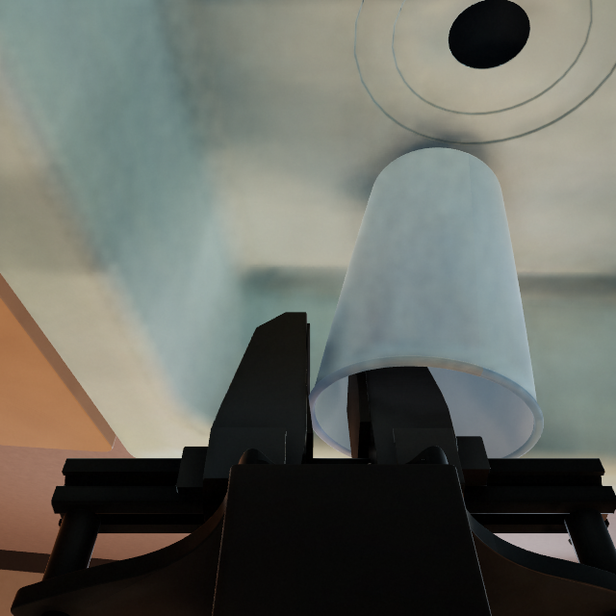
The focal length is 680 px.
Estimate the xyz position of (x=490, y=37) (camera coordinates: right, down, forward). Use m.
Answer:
(0.048, -0.071, 0.181)

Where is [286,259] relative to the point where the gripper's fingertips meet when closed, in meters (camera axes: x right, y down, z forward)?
(-0.012, -0.028, 0.068)

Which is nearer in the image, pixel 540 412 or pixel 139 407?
pixel 540 412

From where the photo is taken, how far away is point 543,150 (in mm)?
182

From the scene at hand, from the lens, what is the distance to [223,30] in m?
0.16

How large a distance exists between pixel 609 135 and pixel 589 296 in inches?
2.56

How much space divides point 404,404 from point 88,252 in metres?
0.07

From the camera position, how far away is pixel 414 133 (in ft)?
0.60

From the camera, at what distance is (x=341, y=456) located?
0.697 feet

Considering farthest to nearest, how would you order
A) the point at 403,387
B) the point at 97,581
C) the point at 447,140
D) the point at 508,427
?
the point at 447,140 > the point at 508,427 > the point at 403,387 > the point at 97,581

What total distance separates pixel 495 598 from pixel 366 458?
0.03m

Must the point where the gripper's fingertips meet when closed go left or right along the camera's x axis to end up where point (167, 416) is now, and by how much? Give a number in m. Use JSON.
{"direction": "left", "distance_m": 0.046}

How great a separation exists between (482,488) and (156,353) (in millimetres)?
93

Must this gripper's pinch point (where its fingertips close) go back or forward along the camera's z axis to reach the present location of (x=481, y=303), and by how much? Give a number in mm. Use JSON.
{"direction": "back", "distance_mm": 21}

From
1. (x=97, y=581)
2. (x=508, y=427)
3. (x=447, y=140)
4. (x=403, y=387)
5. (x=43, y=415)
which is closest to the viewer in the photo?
(x=97, y=581)

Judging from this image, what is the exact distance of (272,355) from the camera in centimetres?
14.2

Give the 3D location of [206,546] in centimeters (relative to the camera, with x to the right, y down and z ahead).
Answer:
(-1.4, 3.4, 9.8)

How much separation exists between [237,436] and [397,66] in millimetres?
100

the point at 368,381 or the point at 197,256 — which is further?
the point at 197,256

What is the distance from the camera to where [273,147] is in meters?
0.19

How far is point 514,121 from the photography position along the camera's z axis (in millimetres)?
176

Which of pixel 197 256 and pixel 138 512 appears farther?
pixel 197 256

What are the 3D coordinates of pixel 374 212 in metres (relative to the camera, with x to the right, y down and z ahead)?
(0.016, -0.024, 0.169)

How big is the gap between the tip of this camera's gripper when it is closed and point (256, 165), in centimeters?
6.6

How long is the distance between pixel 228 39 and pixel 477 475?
11.5cm

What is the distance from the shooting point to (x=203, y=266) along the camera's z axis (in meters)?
0.20

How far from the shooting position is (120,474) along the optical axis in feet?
0.42
